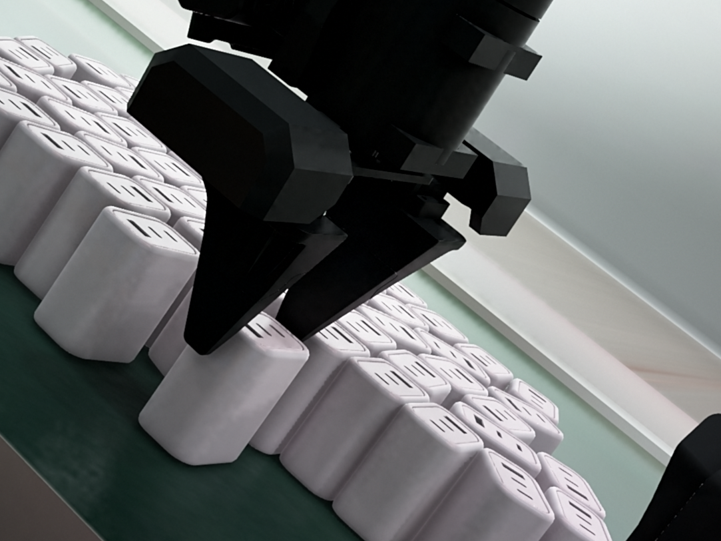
Question: How far does the camera sit from the surface at column 225, row 227 (meters)? A rough figure will do. Tell me briefly.
Answer: The surface at column 225, row 227 has a depth from the camera of 0.46m.

Question: farther from camera: the surface at column 419, row 138 than the surface at column 72, row 141? (yes/no)
Answer: No.

Question: Could you tell me how far apart the surface at column 225, row 227 and the surface at column 255, row 215 really are (meters)? A rough figure will do. Tell me briefly.
Answer: The surface at column 225, row 227 and the surface at column 255, row 215 are 0.07m apart.

